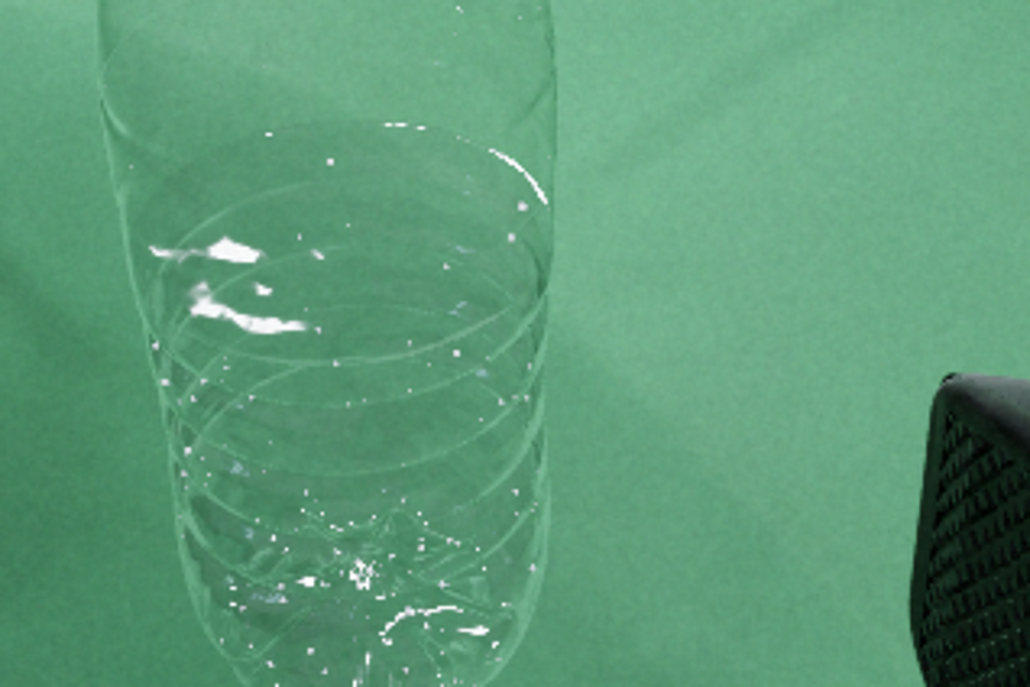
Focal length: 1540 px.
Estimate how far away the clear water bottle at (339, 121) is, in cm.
19.0
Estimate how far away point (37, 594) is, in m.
0.271
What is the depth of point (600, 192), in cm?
36.8
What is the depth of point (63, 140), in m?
0.389
